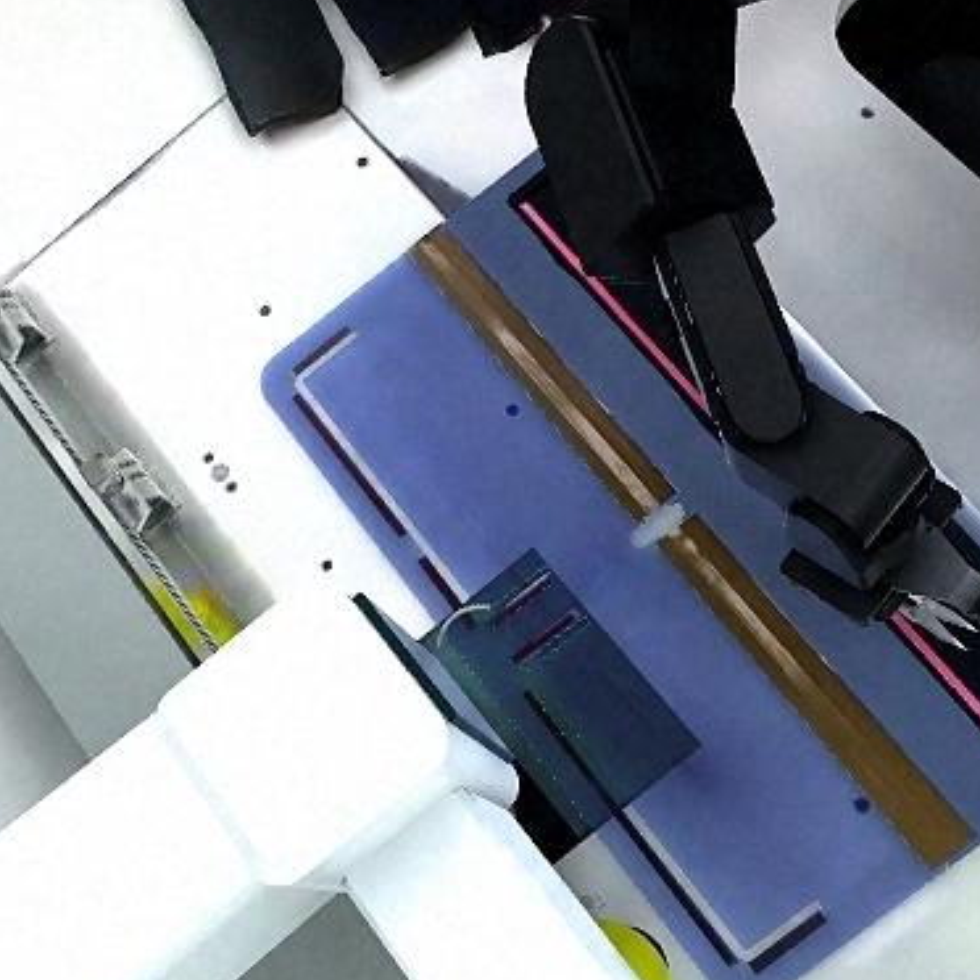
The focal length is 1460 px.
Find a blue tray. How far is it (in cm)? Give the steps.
Location: (696, 704)
Endpoints: (454, 213), (950, 865)
Size in the image = √((950 − 454)² + (865 − 213)²) = 819 px
True size ≈ 62.0 cm
Depth = focal length × true size / size in the image = 1460 × 62.0 / 819 = 110.5 cm
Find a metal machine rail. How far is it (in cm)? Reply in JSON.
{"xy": [130, 596], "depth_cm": 111.3}
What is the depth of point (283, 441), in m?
1.195
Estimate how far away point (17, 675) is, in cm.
120.6
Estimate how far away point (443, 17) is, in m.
1.241
